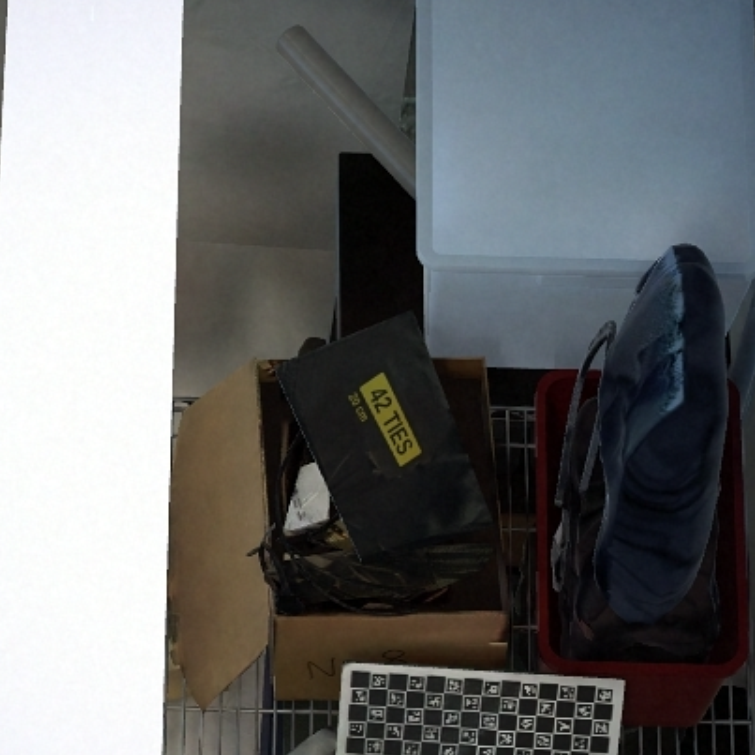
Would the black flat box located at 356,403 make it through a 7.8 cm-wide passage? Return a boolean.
false
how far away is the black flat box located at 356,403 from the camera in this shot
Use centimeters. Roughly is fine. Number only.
433
